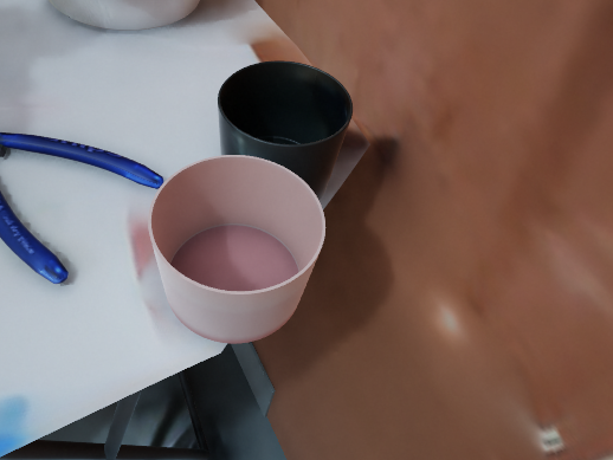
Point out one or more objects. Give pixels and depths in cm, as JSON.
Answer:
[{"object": "blue side cutters", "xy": [17, 240], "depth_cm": 20.4}, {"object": "pale pink cup", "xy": [220, 214], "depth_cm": 22.7}]

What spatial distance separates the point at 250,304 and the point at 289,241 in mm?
65

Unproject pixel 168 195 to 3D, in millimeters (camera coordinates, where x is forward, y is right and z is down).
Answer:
(190, -59, -15)

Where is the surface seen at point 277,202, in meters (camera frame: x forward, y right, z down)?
(0.216, -0.014, -0.013)

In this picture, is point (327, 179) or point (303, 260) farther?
point (327, 179)

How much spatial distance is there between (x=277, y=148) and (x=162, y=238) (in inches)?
2.57

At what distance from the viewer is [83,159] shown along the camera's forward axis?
9.54 inches

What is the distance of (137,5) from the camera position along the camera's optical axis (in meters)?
0.318

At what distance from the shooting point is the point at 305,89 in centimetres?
25.4

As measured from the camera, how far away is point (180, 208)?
20.4cm

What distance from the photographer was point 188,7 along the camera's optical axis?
1.152 feet

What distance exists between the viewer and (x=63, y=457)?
454 millimetres

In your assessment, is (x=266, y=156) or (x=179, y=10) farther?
(x=179, y=10)

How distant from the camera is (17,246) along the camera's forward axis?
20.3 cm

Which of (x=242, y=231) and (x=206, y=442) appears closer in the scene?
(x=242, y=231)

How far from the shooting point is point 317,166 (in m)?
0.223

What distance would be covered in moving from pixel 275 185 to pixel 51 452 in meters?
0.412

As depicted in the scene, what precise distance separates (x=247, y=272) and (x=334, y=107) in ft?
0.334
